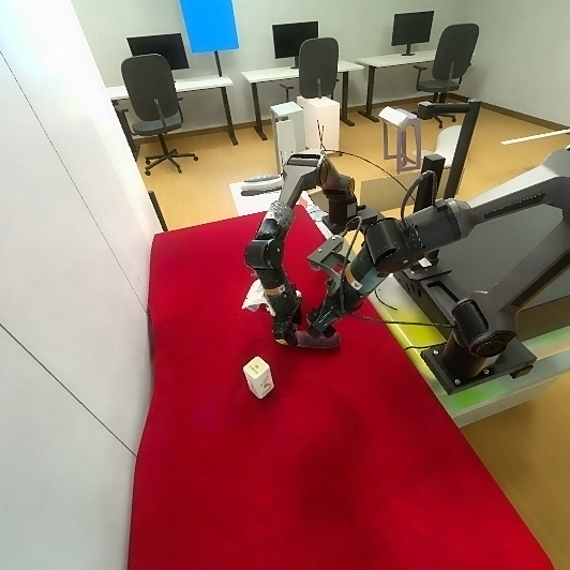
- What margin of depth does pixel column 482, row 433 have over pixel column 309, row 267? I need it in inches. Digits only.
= 11
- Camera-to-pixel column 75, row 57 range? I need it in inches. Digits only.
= 34
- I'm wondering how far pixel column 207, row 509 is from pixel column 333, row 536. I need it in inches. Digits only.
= 9
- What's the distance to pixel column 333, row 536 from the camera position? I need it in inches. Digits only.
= 20
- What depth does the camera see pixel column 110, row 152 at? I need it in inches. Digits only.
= 39
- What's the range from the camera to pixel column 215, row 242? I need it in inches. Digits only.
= 45
